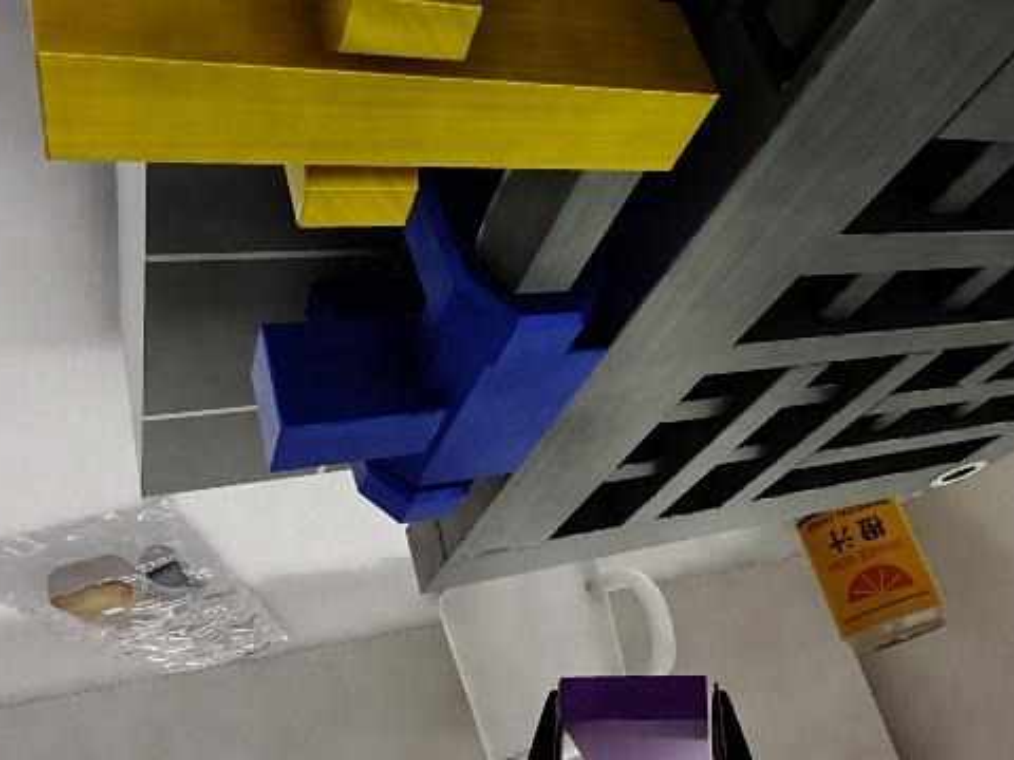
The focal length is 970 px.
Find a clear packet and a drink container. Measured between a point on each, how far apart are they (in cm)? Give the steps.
Clear packet: pixel (121, 568), depth: about 31.0 cm
Drink container: pixel (869, 543), depth: about 56.9 cm
Offset in the image plane: about 31.2 cm
Depth offset = 56.9 - 31.0 = 25.9 cm
Total distance = sqrt(offset in the image plane^2 + depth offset^2) = sqrt(31.2^2 + 25.9^2) = 40.5 cm
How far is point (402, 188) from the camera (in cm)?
7.8
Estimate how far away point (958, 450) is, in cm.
23.7
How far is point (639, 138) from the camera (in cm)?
8.3
